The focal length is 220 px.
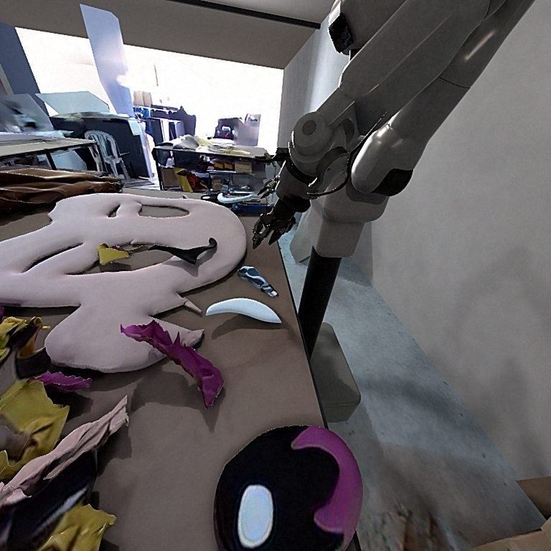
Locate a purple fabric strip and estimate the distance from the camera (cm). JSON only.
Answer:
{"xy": [159, 339], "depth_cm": 40.2}

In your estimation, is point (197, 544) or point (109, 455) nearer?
point (197, 544)

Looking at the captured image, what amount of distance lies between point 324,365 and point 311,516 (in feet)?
3.532

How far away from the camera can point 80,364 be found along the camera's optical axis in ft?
1.228

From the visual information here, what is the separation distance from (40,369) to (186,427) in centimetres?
22.8

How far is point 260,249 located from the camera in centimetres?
82.8

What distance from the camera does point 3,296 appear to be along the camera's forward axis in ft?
1.590

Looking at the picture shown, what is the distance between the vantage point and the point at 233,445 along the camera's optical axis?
0.327m

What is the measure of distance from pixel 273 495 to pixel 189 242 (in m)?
0.705

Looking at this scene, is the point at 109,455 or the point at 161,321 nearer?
the point at 109,455

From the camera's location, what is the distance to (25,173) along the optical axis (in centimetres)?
105.4

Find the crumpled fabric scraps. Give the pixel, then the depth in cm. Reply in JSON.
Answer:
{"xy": [34, 519], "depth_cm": 22.8}

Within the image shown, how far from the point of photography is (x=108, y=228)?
0.798 metres

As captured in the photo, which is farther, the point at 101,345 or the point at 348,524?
the point at 101,345

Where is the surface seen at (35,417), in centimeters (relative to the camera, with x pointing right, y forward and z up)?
(-32.0, 29.5, -19.0)

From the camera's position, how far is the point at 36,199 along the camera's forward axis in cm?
90.2

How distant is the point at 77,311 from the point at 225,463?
1.438ft

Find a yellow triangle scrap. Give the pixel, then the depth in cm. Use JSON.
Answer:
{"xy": [104, 257], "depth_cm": 62.9}

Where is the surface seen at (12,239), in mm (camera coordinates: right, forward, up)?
(-805, 677, 111)

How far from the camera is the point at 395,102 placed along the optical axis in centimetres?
33.5
